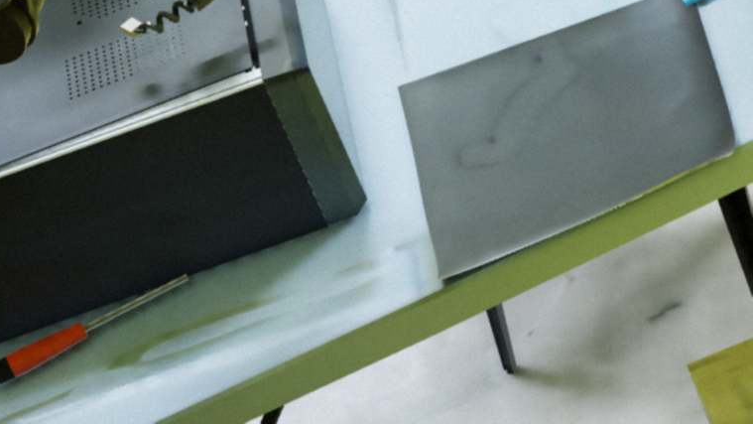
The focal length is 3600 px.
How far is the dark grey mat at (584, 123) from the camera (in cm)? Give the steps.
Real span ≈ 27.4 cm
Opposite edges: (418, 183), (719, 76)
Span in the image = √((719 - 418)² + (183 - 76)²) = 319 px
Depth = focal length × real span / span in the image = 3600 × 27.4 / 319 = 309.2 cm
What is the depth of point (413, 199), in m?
3.108
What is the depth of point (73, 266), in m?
3.117
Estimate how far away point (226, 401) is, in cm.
301.1
